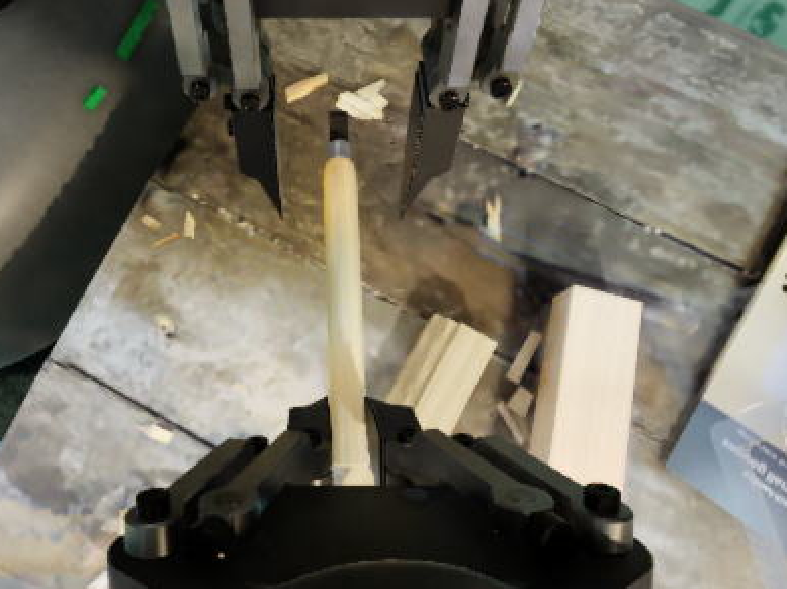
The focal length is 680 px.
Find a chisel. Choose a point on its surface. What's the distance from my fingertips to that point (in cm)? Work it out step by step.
Where the fingertips would meet: at (344, 402), depth: about 23.3 cm
Chisel: at (338, 156), depth: about 24.6 cm
Forward = object depth - fingertip depth = 24.6 - 23.3 = 1.3 cm
Right of the fingertips: about -0.1 cm
Down from the fingertips: about -8.5 cm
Straight-line distance = sqrt(forward^2 + right^2 + down^2) = sqrt(1.3^2 + (-0.1)^2 + (-8.5)^2) = 8.6 cm
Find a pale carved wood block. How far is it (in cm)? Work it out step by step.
Position in the image: (448, 371)
Edges: (408, 358), (471, 391)
Apparent size = sqrt((471 - 408)^2 + (391 - 358)^2) = 71 px
Real size: about 3.2 cm
Depth = focal length * real size / apparent size = 680 * 3.2 / 71 = 30.6 cm
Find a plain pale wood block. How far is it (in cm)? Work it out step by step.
Position in the image: (599, 355)
Edges: (540, 382), (632, 395)
Apparent size = sqrt((632 - 540)^2 + (395 - 382)^2) = 93 px
Real size: about 3.9 cm
Depth = focal length * real size / apparent size = 680 * 3.9 / 93 = 28.5 cm
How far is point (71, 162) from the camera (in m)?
0.402
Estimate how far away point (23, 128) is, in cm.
38.4
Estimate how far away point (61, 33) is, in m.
0.394
